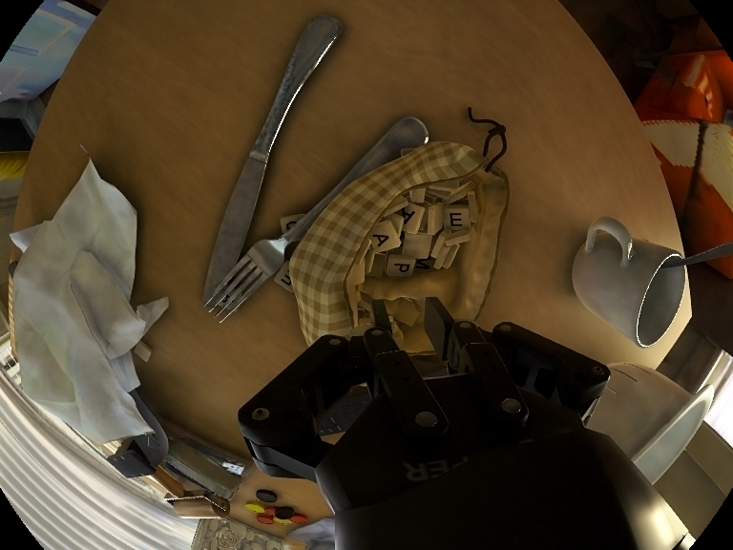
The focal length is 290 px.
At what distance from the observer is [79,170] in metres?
0.175

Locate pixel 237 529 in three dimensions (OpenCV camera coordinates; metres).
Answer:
(-0.231, 0.453, 0.343)

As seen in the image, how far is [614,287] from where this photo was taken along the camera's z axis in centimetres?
16.7

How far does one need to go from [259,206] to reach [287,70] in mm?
104

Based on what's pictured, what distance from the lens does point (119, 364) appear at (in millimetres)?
215

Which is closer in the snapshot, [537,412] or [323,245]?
[537,412]

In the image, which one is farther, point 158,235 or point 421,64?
point 158,235

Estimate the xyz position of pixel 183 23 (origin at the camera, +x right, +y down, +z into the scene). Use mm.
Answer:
(-155, -213, 146)

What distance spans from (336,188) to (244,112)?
0.094m

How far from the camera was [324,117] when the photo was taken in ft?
0.612

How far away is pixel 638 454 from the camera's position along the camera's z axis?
0.366 ft

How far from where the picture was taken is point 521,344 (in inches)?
4.33

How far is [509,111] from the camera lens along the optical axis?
18.9 cm

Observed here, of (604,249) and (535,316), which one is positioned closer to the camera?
(604,249)

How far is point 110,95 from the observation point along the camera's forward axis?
15.7 centimetres

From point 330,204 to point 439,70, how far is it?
0.439 ft

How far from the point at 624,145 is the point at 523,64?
0.473 feet
